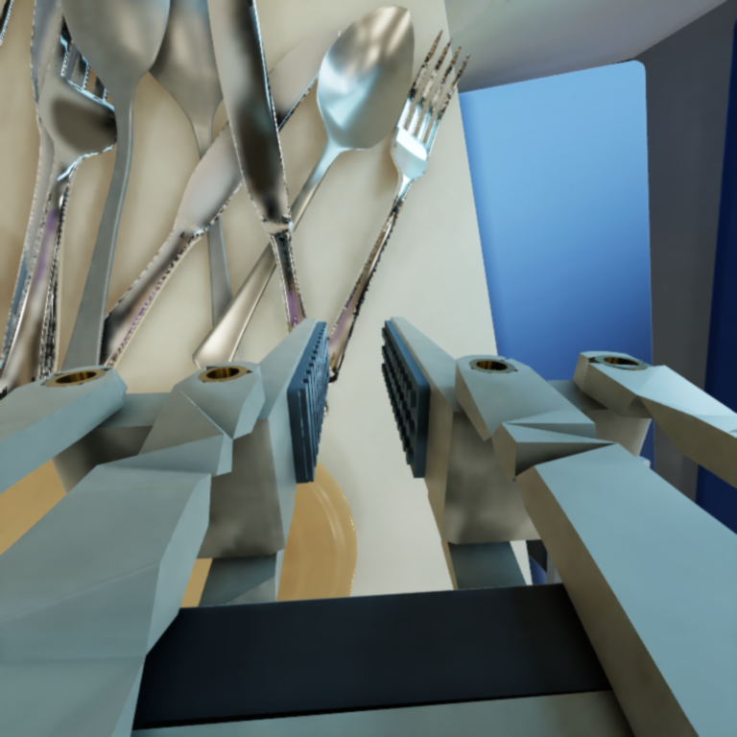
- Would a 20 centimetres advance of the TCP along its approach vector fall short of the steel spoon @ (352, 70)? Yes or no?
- no
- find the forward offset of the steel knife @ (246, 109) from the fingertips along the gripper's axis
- around 6.2 centimetres
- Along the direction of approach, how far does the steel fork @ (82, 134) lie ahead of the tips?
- around 5.9 centimetres
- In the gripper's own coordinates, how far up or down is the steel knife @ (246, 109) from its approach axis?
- up by 8.5 centimetres
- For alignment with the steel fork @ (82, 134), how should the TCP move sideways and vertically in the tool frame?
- left by 10.7 centimetres, then up by 7.4 centimetres
